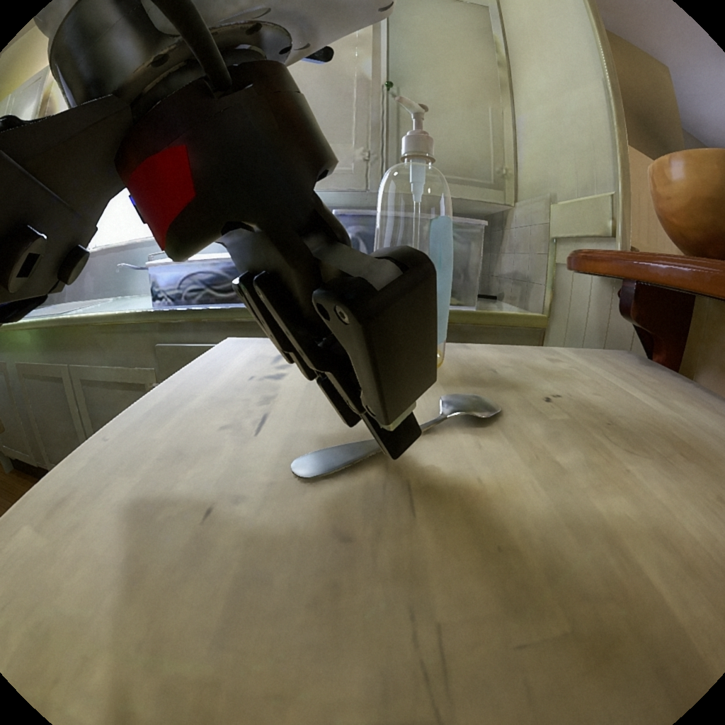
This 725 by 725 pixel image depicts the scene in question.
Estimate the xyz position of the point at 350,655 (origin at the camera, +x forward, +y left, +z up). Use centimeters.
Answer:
(7.0, 0.3, -8.7)

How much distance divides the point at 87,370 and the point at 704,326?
1.57 meters

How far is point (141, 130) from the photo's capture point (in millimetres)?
62

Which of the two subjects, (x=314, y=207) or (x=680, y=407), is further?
(x=680, y=407)

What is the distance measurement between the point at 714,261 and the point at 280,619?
1.421 feet

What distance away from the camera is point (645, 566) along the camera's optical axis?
83 millimetres

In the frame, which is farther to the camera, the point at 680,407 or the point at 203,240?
the point at 680,407

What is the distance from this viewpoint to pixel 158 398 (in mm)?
232

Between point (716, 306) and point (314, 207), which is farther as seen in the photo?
point (716, 306)

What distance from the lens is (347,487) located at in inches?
5.97

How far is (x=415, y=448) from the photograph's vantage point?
187 millimetres

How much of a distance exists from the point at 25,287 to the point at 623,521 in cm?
26.9

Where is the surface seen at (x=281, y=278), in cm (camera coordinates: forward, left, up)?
(10.3, 2.7, 2.8)

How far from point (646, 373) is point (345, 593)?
0.45 meters

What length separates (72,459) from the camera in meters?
0.14

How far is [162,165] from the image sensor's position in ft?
0.23

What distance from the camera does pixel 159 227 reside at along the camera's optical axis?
0.08 m

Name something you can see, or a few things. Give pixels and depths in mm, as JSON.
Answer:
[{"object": "silver spoon", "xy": [340, 458], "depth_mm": 170}]
